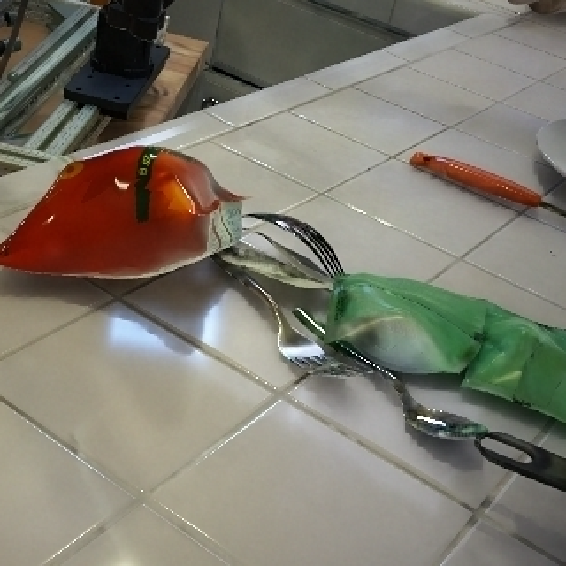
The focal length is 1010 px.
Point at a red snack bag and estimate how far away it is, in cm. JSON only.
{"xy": [124, 190], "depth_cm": 52.9}
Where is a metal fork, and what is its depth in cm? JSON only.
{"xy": [290, 342], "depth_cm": 55.2}
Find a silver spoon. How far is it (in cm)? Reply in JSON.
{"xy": [428, 416], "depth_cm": 51.9}
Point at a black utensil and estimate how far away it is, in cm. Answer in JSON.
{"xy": [549, 474], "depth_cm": 43.3}
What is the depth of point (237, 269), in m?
0.600
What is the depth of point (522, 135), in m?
0.903
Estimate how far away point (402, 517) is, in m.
0.455
